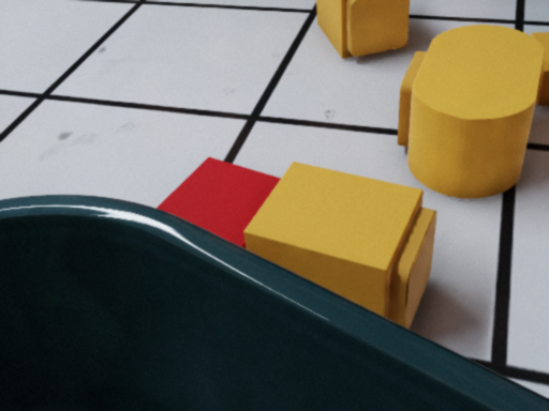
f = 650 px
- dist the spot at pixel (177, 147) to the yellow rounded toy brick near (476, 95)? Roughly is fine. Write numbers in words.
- Four inches
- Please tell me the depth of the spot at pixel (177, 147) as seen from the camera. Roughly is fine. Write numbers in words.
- Ten inches
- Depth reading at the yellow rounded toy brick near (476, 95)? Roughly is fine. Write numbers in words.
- Eight inches
